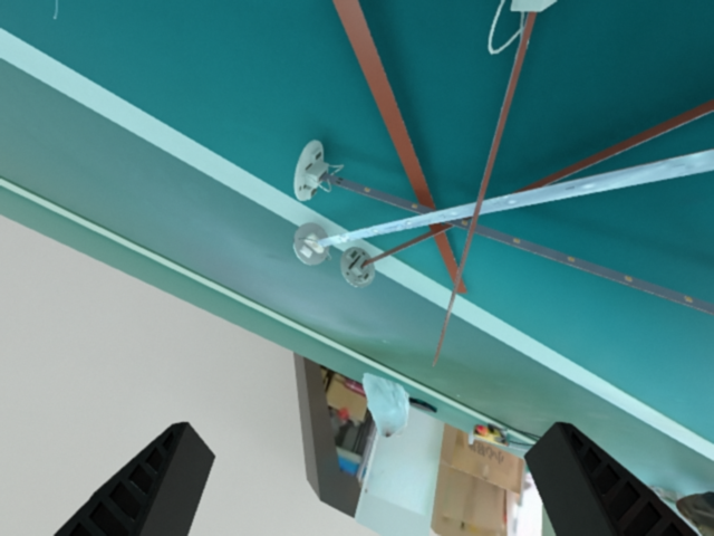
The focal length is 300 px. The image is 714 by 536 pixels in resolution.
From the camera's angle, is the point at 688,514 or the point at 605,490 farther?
the point at 688,514

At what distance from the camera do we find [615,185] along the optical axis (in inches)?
5.09

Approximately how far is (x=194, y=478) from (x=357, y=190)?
0.552 feet

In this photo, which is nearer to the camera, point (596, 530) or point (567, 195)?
point (596, 530)

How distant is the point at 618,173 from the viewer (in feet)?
0.41

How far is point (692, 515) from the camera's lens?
0.61m

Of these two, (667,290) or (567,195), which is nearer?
(567,195)

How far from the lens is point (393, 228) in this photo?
220mm

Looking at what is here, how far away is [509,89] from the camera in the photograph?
116 mm

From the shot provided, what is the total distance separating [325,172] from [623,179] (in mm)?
161

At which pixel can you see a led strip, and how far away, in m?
(532, 13), 0.101 m

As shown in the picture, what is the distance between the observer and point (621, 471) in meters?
0.08

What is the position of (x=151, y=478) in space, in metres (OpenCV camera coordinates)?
(-0.054, 0.055, 0.078)

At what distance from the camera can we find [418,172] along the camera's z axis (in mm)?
186

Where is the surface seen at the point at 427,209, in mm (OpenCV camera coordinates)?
(47, -39, 199)

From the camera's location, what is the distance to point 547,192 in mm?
145

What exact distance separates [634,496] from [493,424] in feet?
2.91
